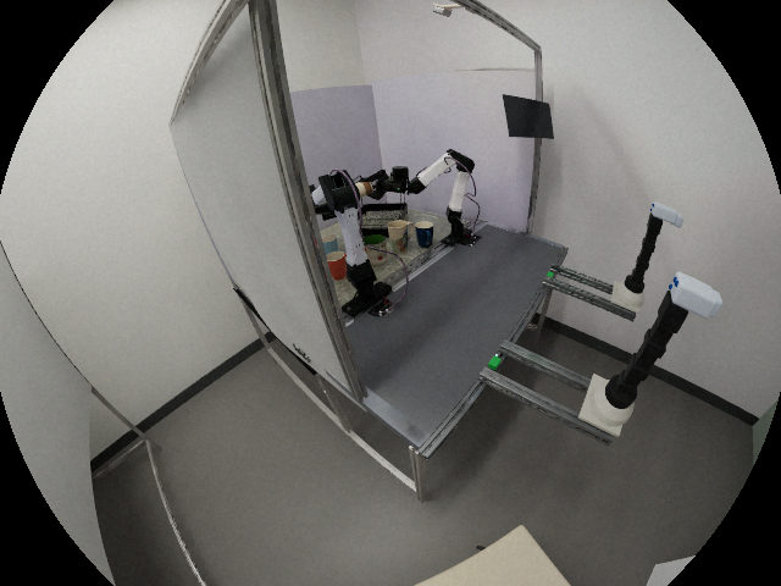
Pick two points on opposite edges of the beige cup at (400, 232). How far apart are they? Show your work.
Actual size ≈ 16.0 cm
Endpoints: (400, 219), (400, 253)
Size in the image = 253 - 219 = 34 px
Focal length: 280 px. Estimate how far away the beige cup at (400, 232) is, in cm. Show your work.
Distance = focal length * actual size / size in the image = 280 * 16.0 / 34 = 131.8 cm
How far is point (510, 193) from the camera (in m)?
1.304
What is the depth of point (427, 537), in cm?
86.6
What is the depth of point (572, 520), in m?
0.765
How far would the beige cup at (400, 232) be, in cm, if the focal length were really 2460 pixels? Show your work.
Distance = focal length * actual size / size in the image = 2460 * 16.0 / 34 = 1157.6 cm
